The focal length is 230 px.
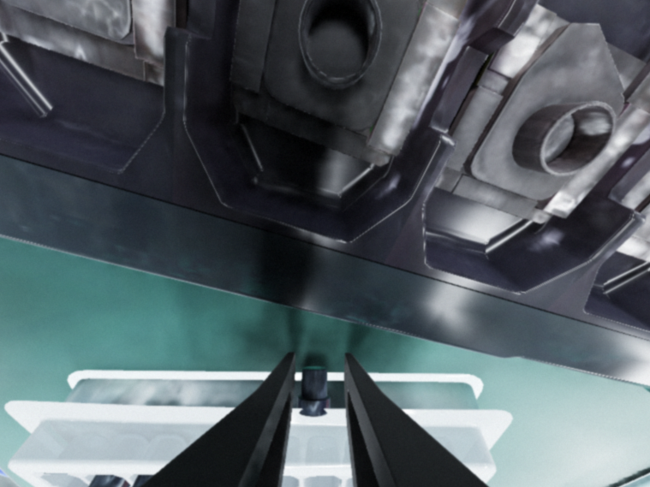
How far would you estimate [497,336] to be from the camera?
7.2cm

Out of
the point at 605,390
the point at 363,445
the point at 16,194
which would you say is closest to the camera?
the point at 16,194

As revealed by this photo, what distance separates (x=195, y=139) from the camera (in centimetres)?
4.6

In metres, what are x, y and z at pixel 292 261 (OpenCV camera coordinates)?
(-0.008, 0.005, 0.059)

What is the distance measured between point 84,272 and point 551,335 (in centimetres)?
16.3

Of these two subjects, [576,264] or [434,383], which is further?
[434,383]

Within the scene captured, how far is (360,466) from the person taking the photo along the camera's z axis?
0.246ft

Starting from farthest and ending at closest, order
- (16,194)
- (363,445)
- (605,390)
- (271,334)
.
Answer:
(605,390) > (271,334) > (363,445) > (16,194)

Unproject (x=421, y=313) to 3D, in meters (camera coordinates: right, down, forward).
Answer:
(0.028, 0.021, 0.067)

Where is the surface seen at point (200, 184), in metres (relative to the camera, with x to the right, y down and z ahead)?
(-0.027, -0.013, 0.049)

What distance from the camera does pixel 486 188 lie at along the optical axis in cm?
6.2

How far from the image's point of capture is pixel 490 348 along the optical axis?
75 millimetres

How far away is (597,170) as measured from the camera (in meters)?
0.058

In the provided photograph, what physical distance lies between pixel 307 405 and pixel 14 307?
0.418ft

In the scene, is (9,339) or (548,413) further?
(548,413)

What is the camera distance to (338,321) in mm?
98

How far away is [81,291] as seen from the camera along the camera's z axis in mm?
90

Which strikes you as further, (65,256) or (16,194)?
(65,256)

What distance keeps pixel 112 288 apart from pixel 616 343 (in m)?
0.178

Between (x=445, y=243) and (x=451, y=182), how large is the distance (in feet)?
0.071

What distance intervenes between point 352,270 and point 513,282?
49 mm

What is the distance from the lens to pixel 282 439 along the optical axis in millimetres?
80
